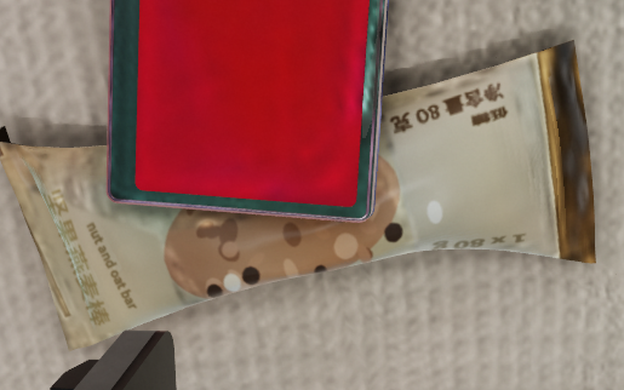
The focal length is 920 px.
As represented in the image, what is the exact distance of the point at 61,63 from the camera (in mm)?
304

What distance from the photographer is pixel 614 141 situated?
29.9 centimetres

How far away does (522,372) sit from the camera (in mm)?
334

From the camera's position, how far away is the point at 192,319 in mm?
336

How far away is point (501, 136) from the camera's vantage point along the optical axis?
0.28 metres

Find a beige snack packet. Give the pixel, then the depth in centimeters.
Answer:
(526, 115), 27.8 centimeters

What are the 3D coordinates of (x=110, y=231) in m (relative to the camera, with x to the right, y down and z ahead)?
(-0.062, 0.012, 0.293)

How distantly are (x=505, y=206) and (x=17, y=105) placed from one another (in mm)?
162

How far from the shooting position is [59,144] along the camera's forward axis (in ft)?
1.03

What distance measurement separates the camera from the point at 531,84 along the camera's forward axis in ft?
0.92

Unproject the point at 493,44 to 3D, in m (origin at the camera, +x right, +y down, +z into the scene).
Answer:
(0.058, -0.048, 0.291)

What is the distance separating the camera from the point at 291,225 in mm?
283
